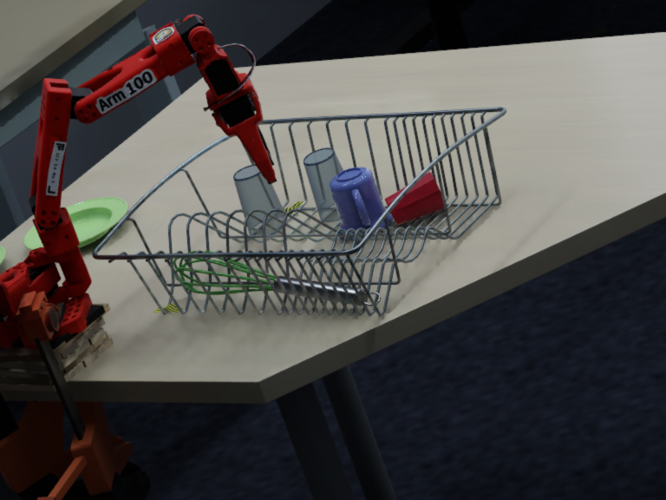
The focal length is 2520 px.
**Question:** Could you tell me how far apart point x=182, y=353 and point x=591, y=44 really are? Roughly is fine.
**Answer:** 2 ft

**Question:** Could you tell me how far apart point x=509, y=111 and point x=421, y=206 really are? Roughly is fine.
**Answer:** 1 ft

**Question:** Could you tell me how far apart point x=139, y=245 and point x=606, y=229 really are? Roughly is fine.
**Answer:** 2 ft

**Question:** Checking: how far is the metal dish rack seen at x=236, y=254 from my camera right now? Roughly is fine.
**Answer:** 8 ft

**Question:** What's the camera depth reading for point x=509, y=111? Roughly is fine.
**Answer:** 9 ft

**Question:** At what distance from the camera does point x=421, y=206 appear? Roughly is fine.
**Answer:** 9 ft

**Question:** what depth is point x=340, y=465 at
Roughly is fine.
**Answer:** 8 ft

